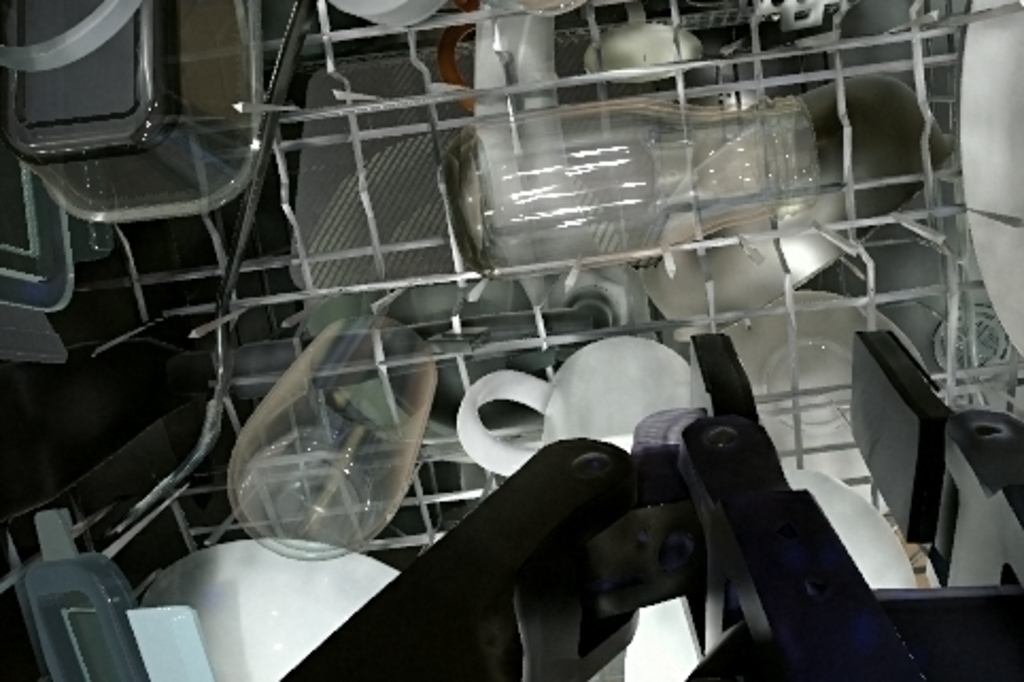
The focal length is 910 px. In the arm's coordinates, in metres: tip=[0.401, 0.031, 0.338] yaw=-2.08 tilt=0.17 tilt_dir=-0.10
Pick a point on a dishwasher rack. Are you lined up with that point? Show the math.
Dishwasher rack: pixel (500, 73)
Where the gripper would land: (715, 222)
Offset right in the image ≈ -0.110 m
Offset up in the image ≈ 0.072 m
Image right, in the arm's axes = (cos(yaw), sin(yaw)) = (cos(-2.08), sin(-2.08)) = (-0.487, -0.873)
Image up, in the arm's axes = (-sin(yaw), cos(yaw)) = (0.873, -0.487)
Move = offset right × image right + offset up × image up = -0.110 × (-0.487, -0.873) + 0.072 × (0.873, -0.487) = (0.116, 0.061) m
New position = tip + move = (0.401, 0.031) + (0.116, 0.061) = (0.517, 0.092) m
Length of the move = √(0.116² + 0.061²) = 0.131 m
Lined up (within 0.02 m)? 0.131 ≥ 0.02, so no
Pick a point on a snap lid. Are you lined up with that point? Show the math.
Snap lid: pixel (137, 642)
Where the gripper would land: (715, 222)
Offset right in the image ≈ -0.245 m
Offset up in the image ≈ -0.162 m
Image right, in the arm's axes = (cos(yaw), sin(yaw)) = (cos(-2.08), sin(-2.08)) = (-0.487, -0.873)
Image up, in the arm's axes = (-sin(yaw), cos(yaw)) = (0.873, -0.487)
Move = offset right × image right + offset up × image up = -0.245 × (-0.487, -0.873) + (-0.162) × (0.873, -0.487) = (-0.022, 0.293) m
New position = tip + move = (0.401, 0.031) + (-0.022, 0.293) = (0.379, 0.324) m
Length of the move = √((-0.022)² + 0.293²) = 0.294 m
Lined up (within 0.02 m)? 0.294 ≥ 0.02, so no
